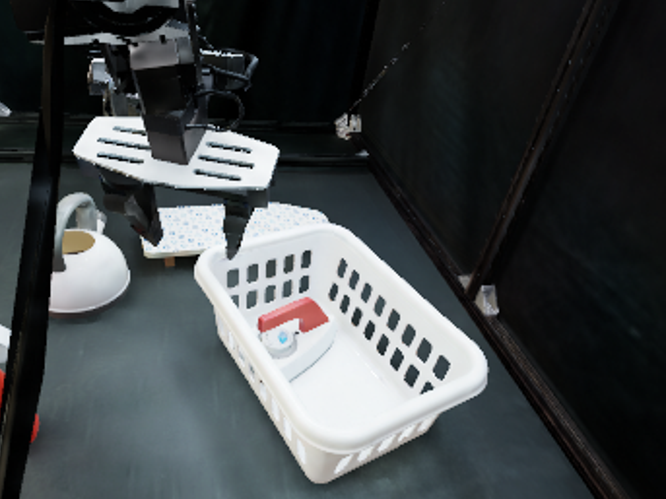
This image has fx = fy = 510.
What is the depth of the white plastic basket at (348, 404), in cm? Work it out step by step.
Physical size ≈ 26.7 cm
Opposite edges: (280, 231), (410, 440)
Size in the image = √((410 − 280)² + (440 − 231)²) = 246 px
Distance from the camera = focal length × physical size ÷ size in the image = 510 × 26.7 ÷ 246 = 55.4 cm
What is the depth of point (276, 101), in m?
1.111
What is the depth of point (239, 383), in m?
0.560
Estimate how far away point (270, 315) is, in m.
0.535
